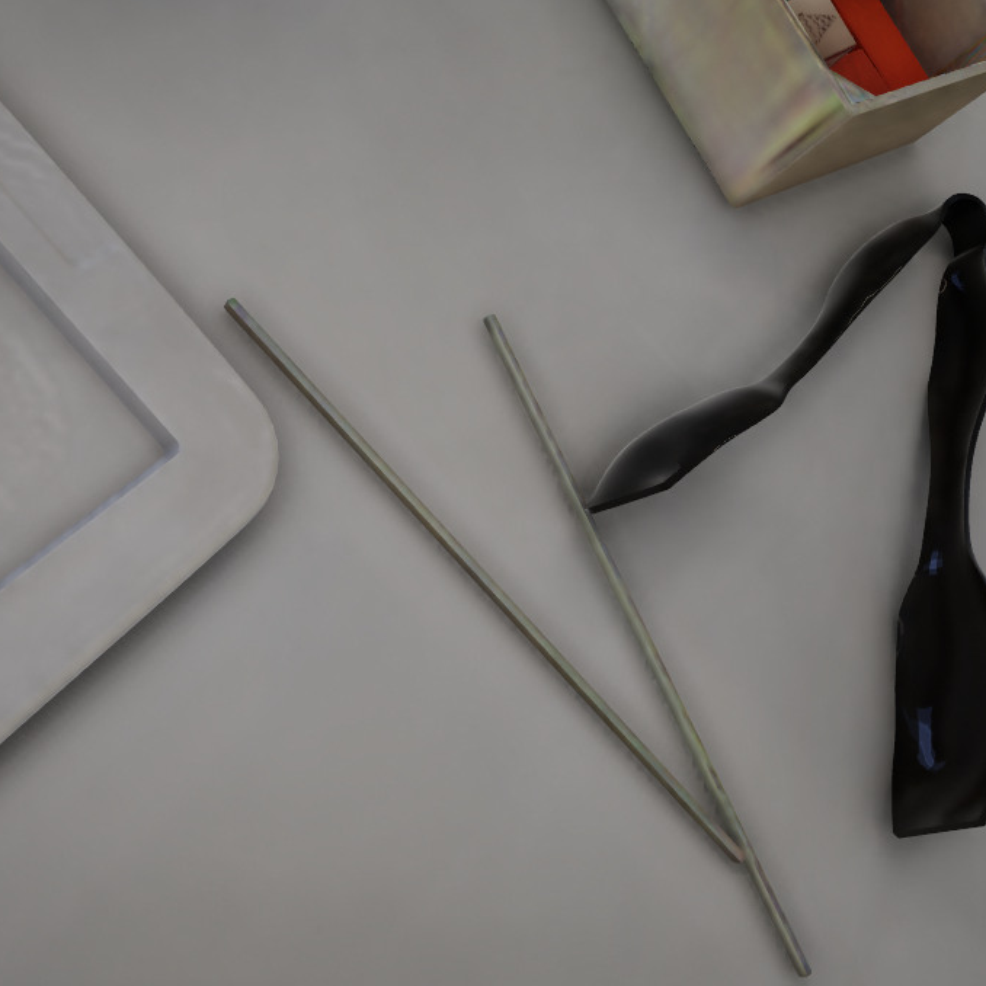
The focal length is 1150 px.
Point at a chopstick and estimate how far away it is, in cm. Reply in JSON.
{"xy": [655, 665], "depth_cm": 35.0}
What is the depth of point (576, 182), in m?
0.416
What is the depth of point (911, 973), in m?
0.354
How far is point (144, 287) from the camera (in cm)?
31.0
